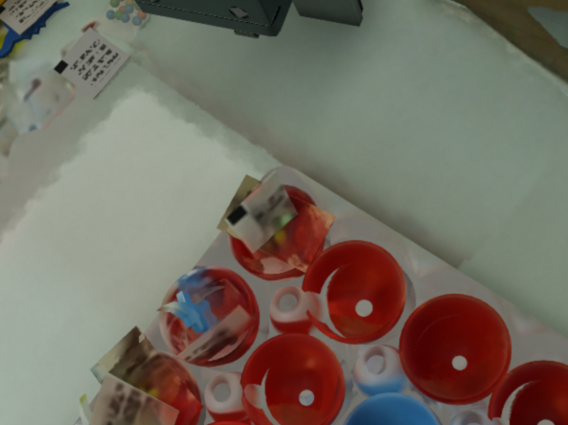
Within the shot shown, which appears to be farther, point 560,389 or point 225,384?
point 225,384

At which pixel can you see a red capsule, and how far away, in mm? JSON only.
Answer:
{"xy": [286, 352], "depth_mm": 287}

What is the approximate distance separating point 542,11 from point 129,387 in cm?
17.6

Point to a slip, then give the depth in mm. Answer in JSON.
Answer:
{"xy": [135, 413], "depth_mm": 273}

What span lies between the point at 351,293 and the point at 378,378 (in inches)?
1.55

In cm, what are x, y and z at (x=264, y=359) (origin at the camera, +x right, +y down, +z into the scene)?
(-0.6, 4.3, 28.4)

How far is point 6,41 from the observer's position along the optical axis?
38.2 centimetres

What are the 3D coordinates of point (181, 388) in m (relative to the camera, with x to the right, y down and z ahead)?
(-0.029, 0.050, 0.275)

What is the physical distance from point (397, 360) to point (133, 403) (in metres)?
0.075

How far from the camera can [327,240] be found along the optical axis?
1.007 ft

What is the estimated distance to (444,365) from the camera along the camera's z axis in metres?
0.283

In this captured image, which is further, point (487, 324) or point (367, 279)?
point (367, 279)

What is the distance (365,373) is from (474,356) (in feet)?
0.122

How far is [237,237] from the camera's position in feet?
0.948

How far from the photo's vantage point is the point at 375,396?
0.265 meters

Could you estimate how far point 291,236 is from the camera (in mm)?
282

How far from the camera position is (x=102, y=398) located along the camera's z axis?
27.6cm

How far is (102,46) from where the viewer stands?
372 mm
